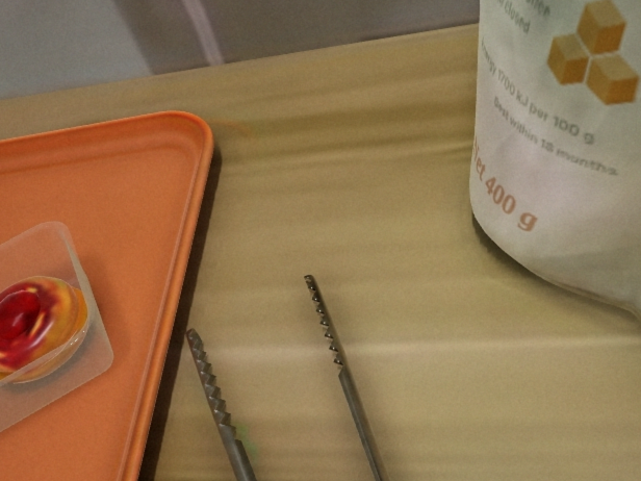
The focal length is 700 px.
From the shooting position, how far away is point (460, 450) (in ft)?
0.689

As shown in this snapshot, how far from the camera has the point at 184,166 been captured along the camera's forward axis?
1.072 ft

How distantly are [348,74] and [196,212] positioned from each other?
0.111m

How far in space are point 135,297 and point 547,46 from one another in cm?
18.3

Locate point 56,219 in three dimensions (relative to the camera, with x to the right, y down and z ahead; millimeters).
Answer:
(-124, -10, 327)

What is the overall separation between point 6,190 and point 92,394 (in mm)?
147

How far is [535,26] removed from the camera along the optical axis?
0.601 ft

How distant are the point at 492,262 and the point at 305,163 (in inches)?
3.94

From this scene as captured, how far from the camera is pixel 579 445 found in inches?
7.96

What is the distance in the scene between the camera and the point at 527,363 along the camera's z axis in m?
0.222

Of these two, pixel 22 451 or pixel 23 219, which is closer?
pixel 22 451

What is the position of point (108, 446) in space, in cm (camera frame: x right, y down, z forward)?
(-7.3, 7.1, 24.0)

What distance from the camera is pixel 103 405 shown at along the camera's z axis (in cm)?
25.2

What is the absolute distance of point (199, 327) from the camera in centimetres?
26.6

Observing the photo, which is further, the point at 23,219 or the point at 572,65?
the point at 23,219

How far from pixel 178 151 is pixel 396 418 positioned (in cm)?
17.7

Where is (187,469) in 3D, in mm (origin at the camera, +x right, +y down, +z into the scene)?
(-44, 75, 230)

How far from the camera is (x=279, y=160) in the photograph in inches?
12.42

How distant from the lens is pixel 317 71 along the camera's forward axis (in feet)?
1.153

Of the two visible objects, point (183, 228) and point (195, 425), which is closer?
point (195, 425)

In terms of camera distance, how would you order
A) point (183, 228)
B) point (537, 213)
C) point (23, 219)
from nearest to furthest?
point (537, 213) < point (183, 228) < point (23, 219)

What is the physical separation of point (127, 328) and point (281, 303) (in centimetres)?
6.2

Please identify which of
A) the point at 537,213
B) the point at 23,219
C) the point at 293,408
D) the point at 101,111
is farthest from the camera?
the point at 101,111
